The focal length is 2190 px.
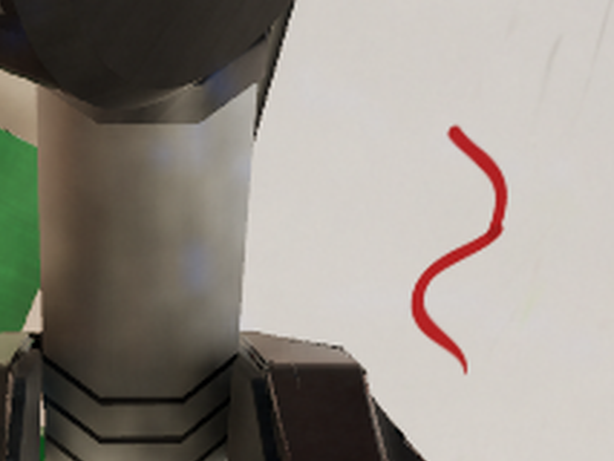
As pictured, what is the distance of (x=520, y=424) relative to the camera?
0.459 meters

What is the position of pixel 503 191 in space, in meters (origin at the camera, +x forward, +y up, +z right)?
(0.432, 0.008, 0.038)

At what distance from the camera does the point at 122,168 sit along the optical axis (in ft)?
0.514

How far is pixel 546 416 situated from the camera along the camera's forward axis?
461 mm

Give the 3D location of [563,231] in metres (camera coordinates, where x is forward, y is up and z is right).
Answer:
(0.443, 0.000, 0.051)

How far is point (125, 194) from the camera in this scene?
0.520 feet

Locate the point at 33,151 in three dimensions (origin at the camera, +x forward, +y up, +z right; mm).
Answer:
(302, 11, -38)

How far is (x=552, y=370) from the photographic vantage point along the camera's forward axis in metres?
0.457

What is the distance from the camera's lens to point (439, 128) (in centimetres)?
41.8

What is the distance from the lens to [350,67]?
0.403 meters

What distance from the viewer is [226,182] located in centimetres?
16.2

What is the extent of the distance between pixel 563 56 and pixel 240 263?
263 millimetres

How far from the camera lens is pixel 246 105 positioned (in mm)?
158
